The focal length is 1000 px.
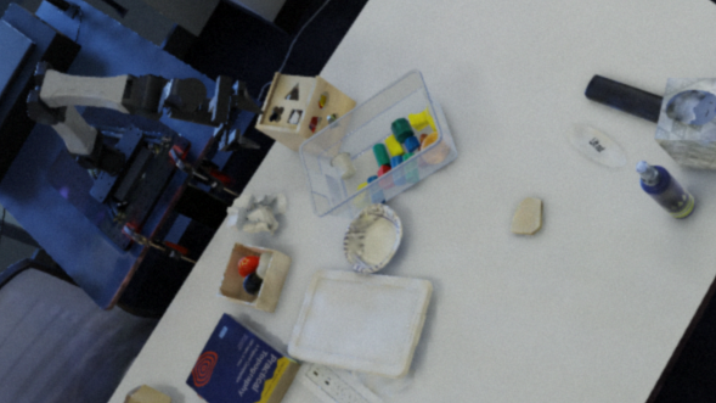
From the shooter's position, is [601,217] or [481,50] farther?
[481,50]

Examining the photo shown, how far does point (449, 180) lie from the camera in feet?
6.816

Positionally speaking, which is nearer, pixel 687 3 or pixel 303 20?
pixel 687 3

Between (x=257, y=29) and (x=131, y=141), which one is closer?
(x=131, y=141)

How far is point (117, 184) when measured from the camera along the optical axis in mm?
2435

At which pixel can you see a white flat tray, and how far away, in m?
(387, 335), 1.990 m

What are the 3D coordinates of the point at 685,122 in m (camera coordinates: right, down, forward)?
(0.546, -0.132, 1.666)

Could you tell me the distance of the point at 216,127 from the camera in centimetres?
204.7

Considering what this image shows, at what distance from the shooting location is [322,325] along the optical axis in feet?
6.937

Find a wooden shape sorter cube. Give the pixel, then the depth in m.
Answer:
(302, 93), 2.239 m

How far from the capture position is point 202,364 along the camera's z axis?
7.374 ft

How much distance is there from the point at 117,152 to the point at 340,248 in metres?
0.632

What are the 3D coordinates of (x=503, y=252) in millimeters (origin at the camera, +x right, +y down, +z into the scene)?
(283, 99, 1939)

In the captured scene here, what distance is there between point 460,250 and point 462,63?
42.9 cm

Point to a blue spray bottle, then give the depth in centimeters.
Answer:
(658, 189), 164.1 centimeters

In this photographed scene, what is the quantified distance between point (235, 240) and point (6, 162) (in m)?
0.828

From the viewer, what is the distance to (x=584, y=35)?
200.2cm

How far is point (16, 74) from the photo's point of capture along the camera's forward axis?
2.768 metres

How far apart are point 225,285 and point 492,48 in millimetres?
803

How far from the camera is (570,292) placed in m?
1.825

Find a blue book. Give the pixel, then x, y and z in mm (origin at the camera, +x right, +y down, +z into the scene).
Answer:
(259, 375), at (-211, 372, 2141)
